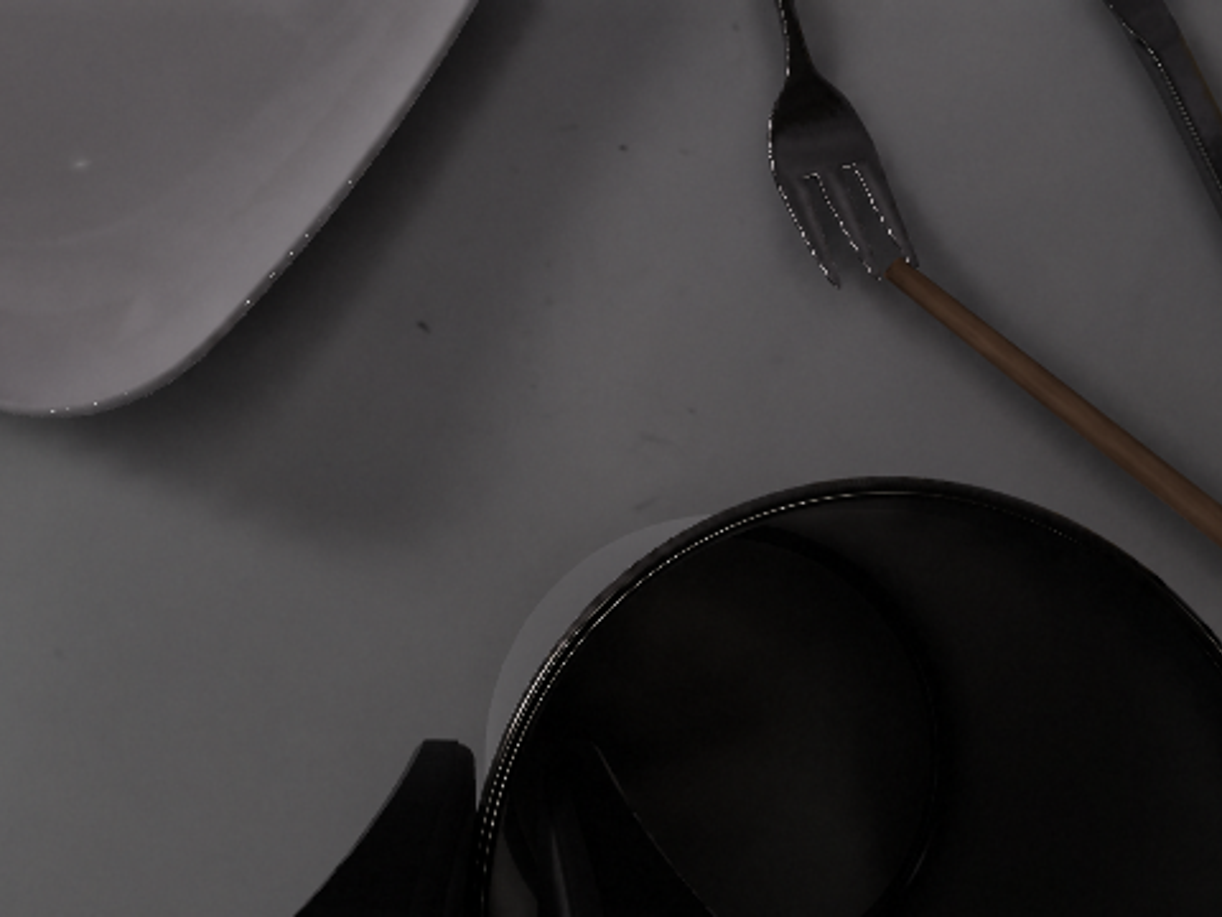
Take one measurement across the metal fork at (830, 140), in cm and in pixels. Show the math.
True size ≈ 2.4 cm
Endpoints: (769, 164), (865, 128)
Size in pixels = √((865 - 769)² + (164 - 128)²) = 103 px
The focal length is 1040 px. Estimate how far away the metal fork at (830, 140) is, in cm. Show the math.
Distance = focal length × true size / size in pixels = 1040 × 2.4 / 103 = 24.2 cm
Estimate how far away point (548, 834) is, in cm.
10.1
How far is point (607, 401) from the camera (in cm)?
22.9
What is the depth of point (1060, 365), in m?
0.24
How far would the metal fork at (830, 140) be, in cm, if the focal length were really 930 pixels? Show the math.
Distance = focal length × true size / size in pixels = 930 × 2.4 / 103 = 21.7 cm
